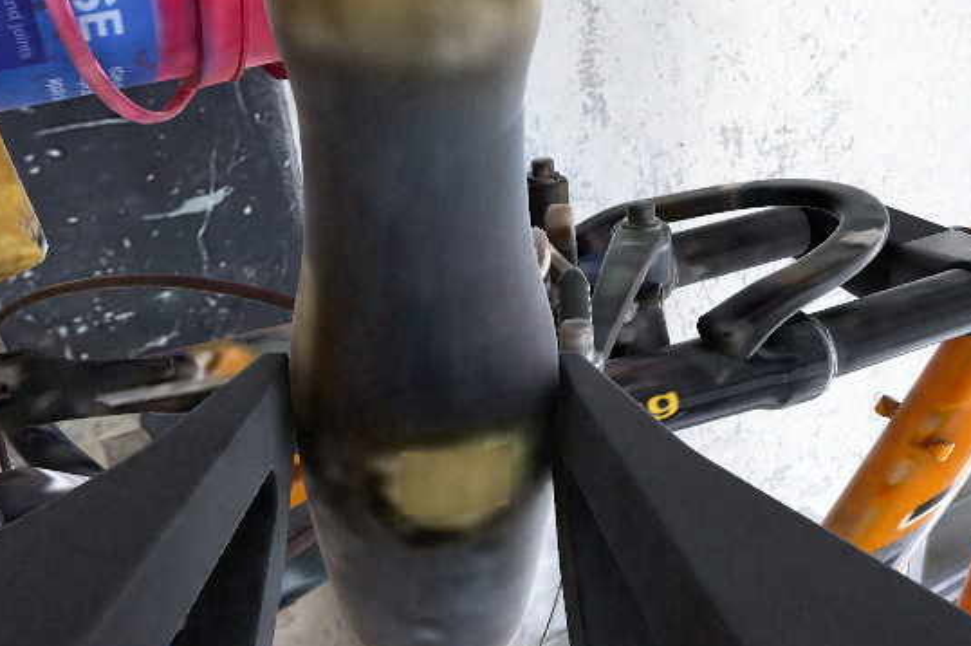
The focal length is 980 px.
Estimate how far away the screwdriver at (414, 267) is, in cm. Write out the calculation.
Physical size ≈ 2.5 cm
Opposite edges: (299, 270), (537, 264)
Size in the image = √((537 − 299)² + (270 − 264)²) = 238 px
Distance from the camera = focal length × physical size / size in the image = 980 × 2.5 / 238 = 10.3 cm
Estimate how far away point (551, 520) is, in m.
0.94
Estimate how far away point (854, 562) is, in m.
0.07
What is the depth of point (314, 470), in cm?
11.7
